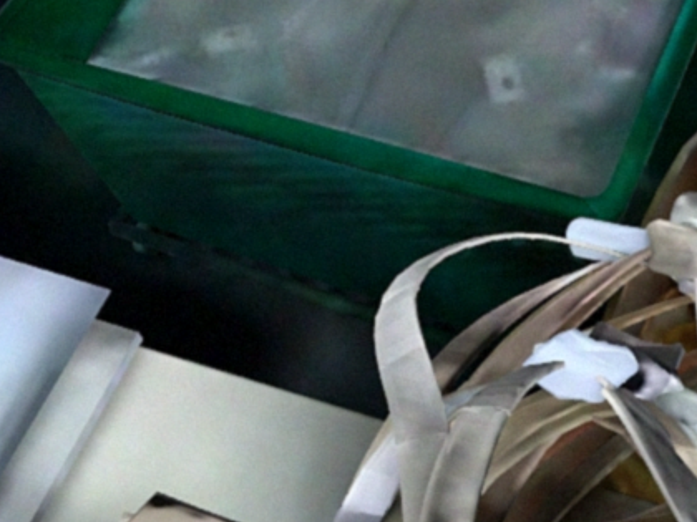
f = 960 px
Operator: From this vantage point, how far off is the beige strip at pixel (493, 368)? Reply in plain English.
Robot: The distance between the lens and the beige strip at pixel (493, 368) is 42 centimeters.
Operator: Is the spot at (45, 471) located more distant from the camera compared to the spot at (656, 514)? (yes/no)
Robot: Yes
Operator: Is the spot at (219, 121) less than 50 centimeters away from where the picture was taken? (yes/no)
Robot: No
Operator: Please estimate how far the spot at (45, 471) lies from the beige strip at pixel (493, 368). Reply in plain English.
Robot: Straight-line distance, the spot at (45, 471) to the beige strip at pixel (493, 368): 26 centimeters.
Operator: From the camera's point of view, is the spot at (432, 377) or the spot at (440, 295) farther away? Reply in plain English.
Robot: Between the spot at (440, 295) and the spot at (432, 377), the more distant from the lens is the spot at (440, 295).
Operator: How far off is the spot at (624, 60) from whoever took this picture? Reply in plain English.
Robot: Looking through the camera, the spot at (624, 60) is about 115 centimeters away.
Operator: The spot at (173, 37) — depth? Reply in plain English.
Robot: The image puts the spot at (173, 37) at a depth of 132 centimeters.
